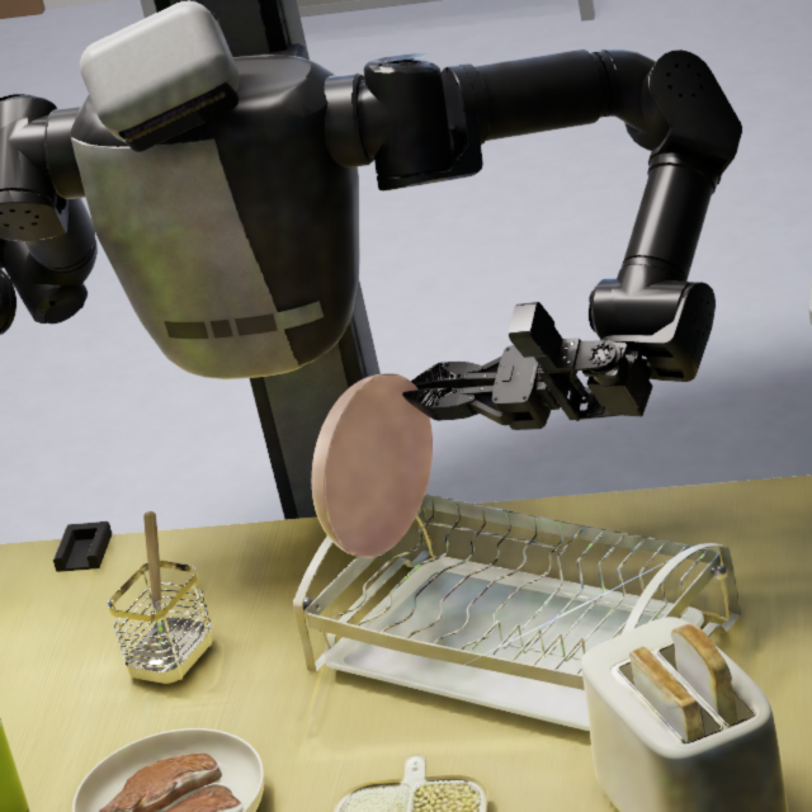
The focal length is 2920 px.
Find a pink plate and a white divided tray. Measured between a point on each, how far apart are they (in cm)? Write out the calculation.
Pink plate: pixel (388, 495), depth ≈ 335.0 cm
White divided tray: pixel (419, 769), depth ≈ 310.0 cm
Offset across the image ≈ 28.5 cm
Depth offset = 335.0 - 310.0 = 25.0 cm
Total distance = √(offset across the image² + depth offset²) = √(28.5² + 25.0²) = 37.9 cm
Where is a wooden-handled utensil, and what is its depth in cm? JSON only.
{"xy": [149, 524], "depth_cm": 338.4}
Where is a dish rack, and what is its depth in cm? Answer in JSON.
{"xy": [310, 604], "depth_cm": 329.4}
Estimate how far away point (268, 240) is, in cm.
325.9
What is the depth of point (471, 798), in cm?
305.0
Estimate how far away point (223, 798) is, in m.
3.131
